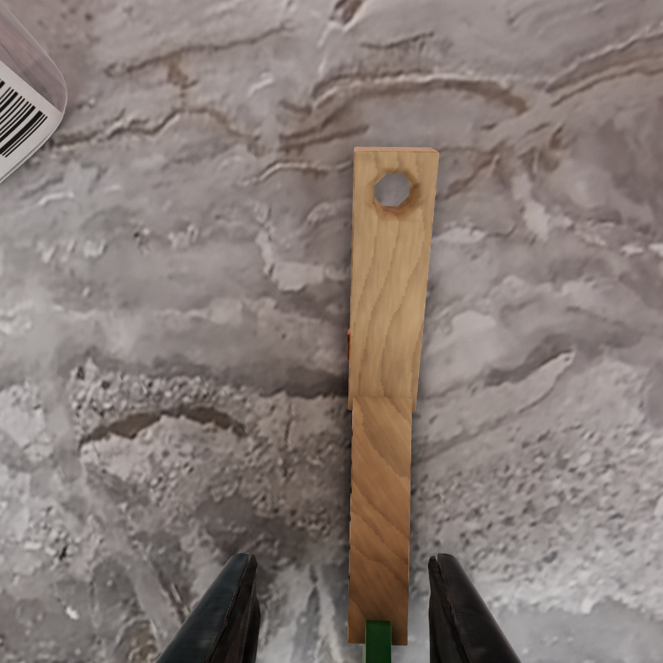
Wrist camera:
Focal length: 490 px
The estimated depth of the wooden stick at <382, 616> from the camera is 9.8 cm.
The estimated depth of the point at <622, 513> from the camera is 11.3 cm.
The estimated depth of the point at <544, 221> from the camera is 11.8 cm.
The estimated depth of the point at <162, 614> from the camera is 11.5 cm.
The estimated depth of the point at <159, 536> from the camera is 11.7 cm.
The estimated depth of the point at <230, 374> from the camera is 11.8 cm.
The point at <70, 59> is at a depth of 12.4 cm.
